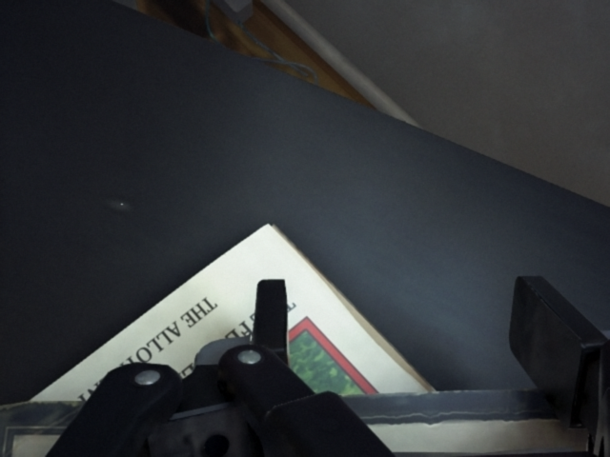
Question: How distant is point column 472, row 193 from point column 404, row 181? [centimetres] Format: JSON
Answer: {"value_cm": 2.4}

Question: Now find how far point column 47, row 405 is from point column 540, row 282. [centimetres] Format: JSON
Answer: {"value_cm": 12.0}

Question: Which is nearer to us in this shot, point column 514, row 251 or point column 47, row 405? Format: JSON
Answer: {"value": "point column 47, row 405"}

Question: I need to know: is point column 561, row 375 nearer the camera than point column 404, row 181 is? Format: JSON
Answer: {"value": true}

